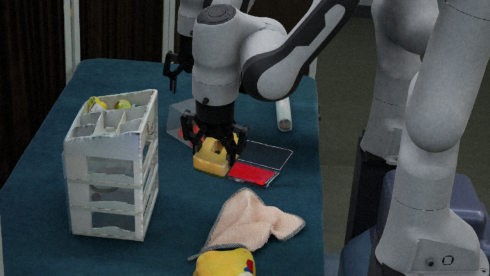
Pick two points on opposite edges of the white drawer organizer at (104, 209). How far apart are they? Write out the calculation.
True size: about 30.6 cm
Edges: (109, 95), (109, 238)
Size in the image = 238 - 95 = 143 px
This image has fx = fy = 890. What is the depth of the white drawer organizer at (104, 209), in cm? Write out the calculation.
Distance from the camera = focal length * true size / size in the image = 890 * 30.6 / 143 = 190.4 cm
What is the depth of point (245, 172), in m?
2.069
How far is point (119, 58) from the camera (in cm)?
288.5
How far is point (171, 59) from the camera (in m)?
2.183
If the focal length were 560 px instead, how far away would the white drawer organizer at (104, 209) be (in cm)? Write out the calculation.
Distance from the camera = focal length * true size / size in the image = 560 * 30.6 / 143 = 119.8 cm
